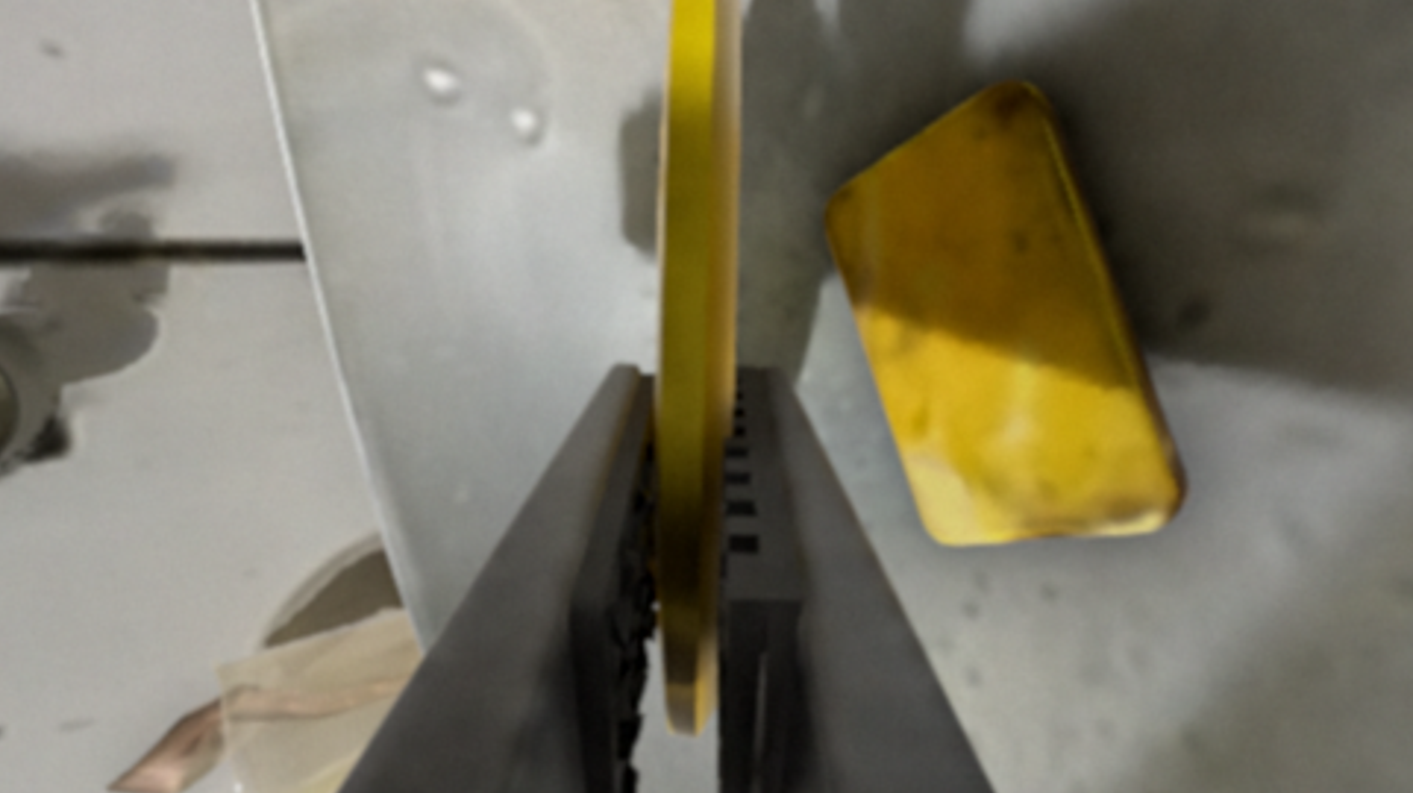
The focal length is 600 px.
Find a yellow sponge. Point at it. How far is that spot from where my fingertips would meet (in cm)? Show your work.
Where the fingertips would meet: at (696, 460), depth ≈ 7.2 cm
Yellow sponge: at (994, 239), depth ≈ 13.4 cm
Forward = object depth - fingertip depth = 13.4 - 7.2 = 6.2 cm
Right of the fingertips ≈ 6.5 cm
Down from the fingertips ≈ -4.6 cm
Straight-line distance = √(forward² + right² + down²) = √(6.2² + 6.5² + (-4.6)²) = 10.1 cm
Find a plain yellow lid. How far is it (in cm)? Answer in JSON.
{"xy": [703, 368], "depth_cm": 4.7}
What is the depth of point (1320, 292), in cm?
11.0
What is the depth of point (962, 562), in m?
0.17
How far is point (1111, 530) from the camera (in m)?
0.13
